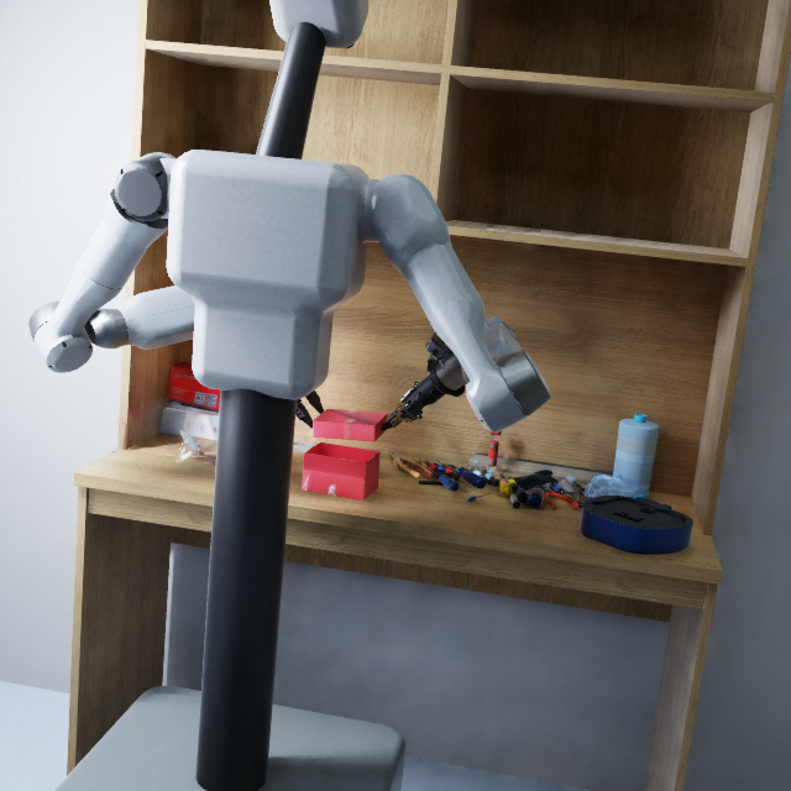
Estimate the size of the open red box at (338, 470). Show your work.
Actual size ≈ 15.4 cm
Endpoints: (303, 465), (378, 476)
Size in pixels = √((378 - 303)² + (476 - 465)²) = 76 px
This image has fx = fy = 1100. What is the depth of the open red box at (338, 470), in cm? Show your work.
Depth = focal length · actual size / size in pixels = 1100 · 15.4 / 76 = 222.9 cm
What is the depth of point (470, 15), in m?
2.177
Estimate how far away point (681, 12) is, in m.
2.193
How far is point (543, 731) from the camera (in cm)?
255.3
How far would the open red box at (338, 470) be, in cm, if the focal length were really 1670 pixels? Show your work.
Depth = focal length · actual size / size in pixels = 1670 · 15.4 / 76 = 338.4 cm
